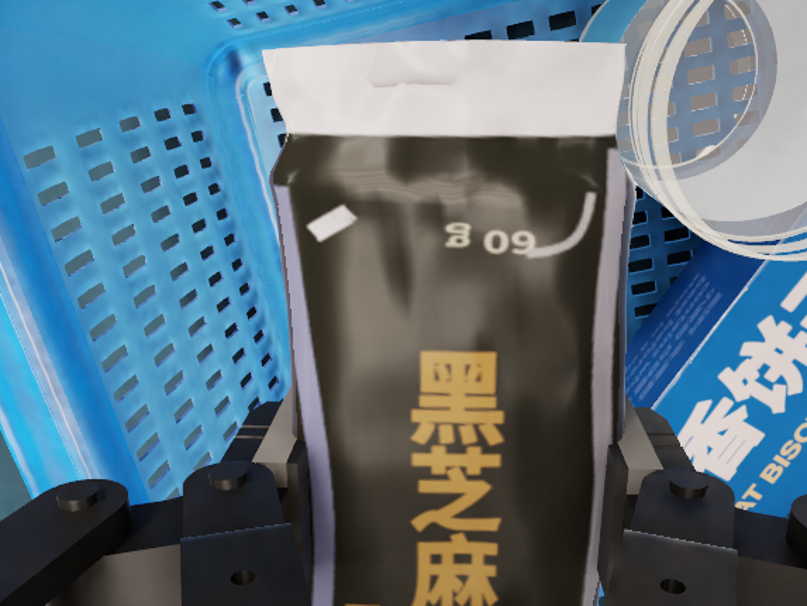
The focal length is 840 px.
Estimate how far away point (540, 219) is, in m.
0.111
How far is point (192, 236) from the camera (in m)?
0.218
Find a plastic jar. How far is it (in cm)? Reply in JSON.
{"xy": [768, 113], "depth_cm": 15.7}
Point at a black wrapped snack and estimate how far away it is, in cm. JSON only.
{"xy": [495, 162], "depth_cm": 11.0}
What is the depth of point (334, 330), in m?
0.119
